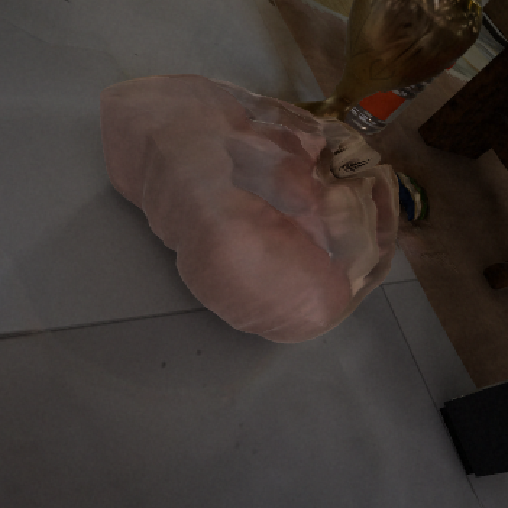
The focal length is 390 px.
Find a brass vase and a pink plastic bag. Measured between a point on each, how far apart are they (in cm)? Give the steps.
Brass vase: at (440, 2), depth ≈ 31.3 cm
Pink plastic bag: at (290, 207), depth ≈ 22.7 cm
Difference in the image plane ≈ 19.8 cm
Depth difference = 31.3 - 22.7 = 8.6 cm
Total distance = √(difference in the image plane² + depth difference²) = √(19.8² + 8.6²) = 21.6 cm
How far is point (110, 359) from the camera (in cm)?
22.8
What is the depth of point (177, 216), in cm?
22.9
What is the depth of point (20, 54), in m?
0.317
